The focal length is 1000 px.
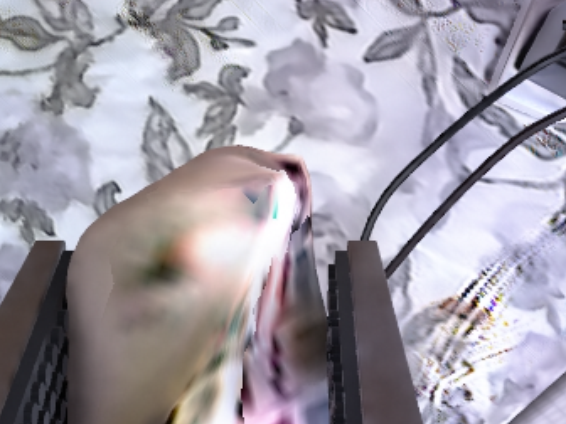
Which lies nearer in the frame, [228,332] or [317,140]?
[228,332]

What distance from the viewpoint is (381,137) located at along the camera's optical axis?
0.565 metres

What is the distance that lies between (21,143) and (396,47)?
0.218 m

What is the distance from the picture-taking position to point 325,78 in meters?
0.558

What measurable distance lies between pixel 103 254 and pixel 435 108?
0.450 metres

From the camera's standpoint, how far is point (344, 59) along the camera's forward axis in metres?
0.560

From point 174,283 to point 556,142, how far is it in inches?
18.49

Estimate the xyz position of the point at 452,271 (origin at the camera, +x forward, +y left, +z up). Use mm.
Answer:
(566, -96, -34)

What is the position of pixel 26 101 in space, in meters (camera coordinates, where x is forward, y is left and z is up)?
(0.558, 0.144, 0.062)

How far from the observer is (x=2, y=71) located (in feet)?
1.826

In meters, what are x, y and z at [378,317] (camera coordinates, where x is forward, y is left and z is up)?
(0.134, -0.013, -0.014)

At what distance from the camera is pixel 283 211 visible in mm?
132

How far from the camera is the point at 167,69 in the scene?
22.07 inches

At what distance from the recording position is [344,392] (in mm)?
122

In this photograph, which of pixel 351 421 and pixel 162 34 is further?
pixel 162 34

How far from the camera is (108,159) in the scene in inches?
22.00

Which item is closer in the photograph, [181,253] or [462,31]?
[181,253]

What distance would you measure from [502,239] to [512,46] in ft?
0.362

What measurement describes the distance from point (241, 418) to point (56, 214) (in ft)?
1.441

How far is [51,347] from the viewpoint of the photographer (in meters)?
0.132

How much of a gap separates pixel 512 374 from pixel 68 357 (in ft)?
1.517
